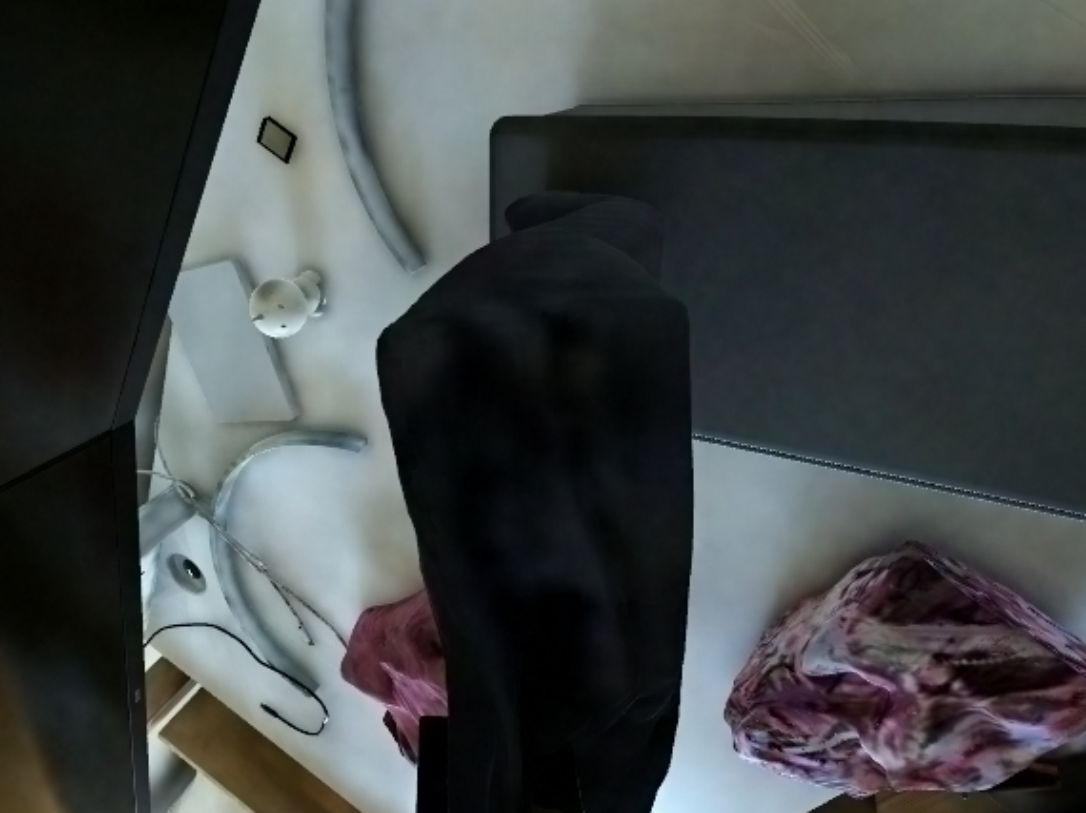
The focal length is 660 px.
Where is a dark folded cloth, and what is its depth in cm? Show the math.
Position in the image: (580, 617)
Endpoints: (423, 577), (693, 537)
Apparent span = sqrt((693 - 423)^2 + (577 - 537)^2) = 273 px
Real span: about 3.5 cm
Distance from the camera = focal length * real span / apparent span = 660 * 3.5 / 273 = 8.5 cm
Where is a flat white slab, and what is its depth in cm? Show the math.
Position in the image: (216, 345)
Endpoints: (197, 266), (256, 420)
Apparent span = sqrt((256 - 197)^2 + (420 - 266)^2) = 165 px
Real span: about 15.7 cm
Distance from the camera = focal length * real span / apparent span = 660 * 15.7 / 165 = 62.8 cm
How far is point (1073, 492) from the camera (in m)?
0.27
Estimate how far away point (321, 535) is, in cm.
70.2
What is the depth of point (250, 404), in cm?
65.0
